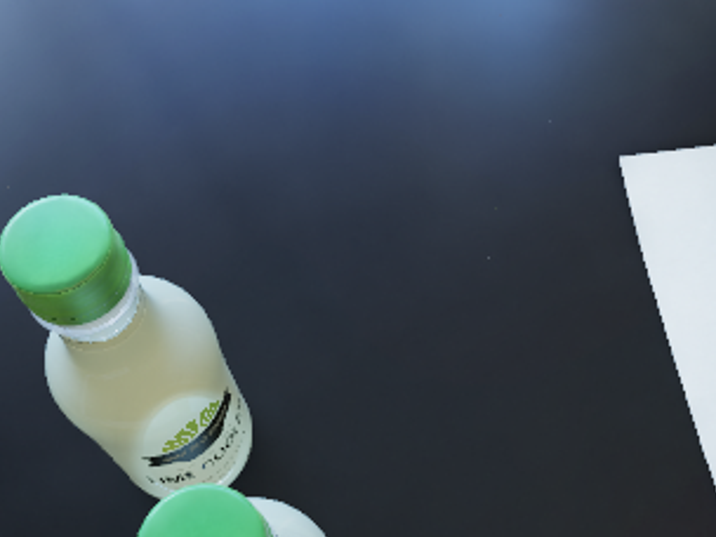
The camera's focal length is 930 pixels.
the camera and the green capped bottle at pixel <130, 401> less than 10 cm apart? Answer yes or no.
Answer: no
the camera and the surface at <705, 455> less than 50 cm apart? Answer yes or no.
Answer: yes
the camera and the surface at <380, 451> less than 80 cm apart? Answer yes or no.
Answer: yes
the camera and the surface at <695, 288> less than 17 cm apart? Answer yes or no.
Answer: no
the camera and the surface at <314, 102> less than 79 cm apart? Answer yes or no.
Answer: yes
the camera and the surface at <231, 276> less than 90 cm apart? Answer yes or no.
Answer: yes
